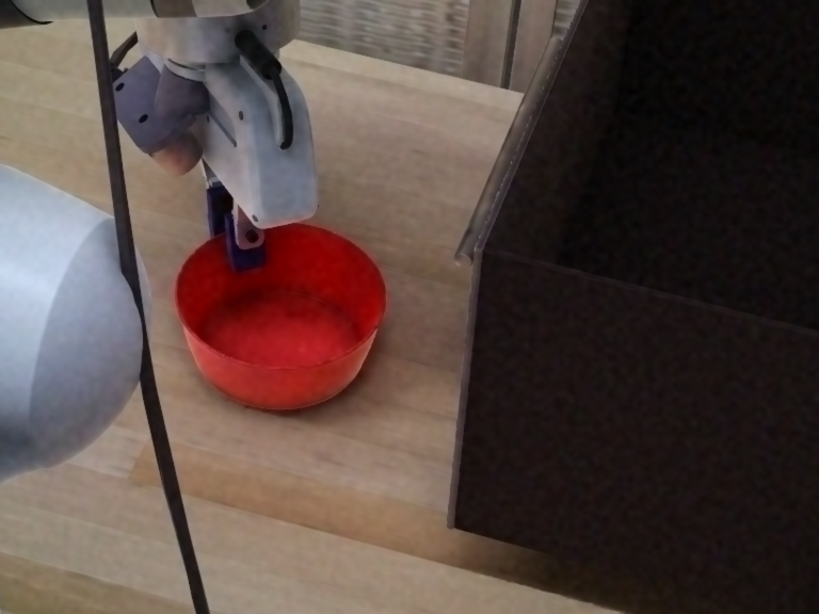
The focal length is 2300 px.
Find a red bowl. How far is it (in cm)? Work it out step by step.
Position in the image: (293, 342)
Endpoints: (183, 330), (386, 304)
Size in the image = sqrt((386 - 183)**2 + (330 - 304)**2) = 205 px
Physical size ~ 11.5 cm
Depth = focal length * physical size / size in the image = 2300 * 11.5 / 205 = 129.0 cm
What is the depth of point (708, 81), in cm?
138.3
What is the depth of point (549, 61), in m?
1.29
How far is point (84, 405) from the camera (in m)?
0.80
